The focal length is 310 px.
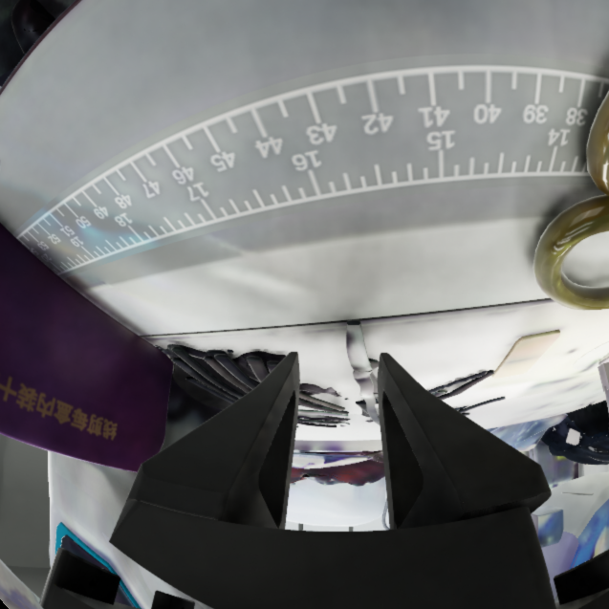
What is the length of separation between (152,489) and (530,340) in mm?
145

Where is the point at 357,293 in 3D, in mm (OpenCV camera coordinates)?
(16, -3, 92)

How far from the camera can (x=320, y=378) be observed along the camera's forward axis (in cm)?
16.7

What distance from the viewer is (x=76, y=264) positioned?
8.8cm

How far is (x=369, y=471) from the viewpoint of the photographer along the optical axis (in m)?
0.759

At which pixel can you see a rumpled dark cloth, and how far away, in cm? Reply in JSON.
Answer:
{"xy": [604, 455], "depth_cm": 31.4}

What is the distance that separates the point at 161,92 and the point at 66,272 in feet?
0.287

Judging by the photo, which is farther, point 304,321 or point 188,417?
point 188,417

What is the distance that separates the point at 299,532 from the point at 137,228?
0.078m

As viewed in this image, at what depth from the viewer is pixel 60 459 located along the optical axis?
0.164m

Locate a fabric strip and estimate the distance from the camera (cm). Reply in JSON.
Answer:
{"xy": [354, 353], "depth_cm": 12.3}

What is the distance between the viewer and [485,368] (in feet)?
0.481

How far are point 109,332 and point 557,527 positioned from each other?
0.241 meters

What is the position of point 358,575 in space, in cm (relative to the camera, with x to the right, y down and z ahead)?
(0.7, 3.8, 3.1)

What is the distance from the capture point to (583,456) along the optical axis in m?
0.365

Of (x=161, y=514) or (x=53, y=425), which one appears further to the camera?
(x=53, y=425)

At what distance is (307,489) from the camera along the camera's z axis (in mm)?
879

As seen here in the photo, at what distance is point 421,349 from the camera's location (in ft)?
0.412

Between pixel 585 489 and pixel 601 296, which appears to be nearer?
pixel 601 296
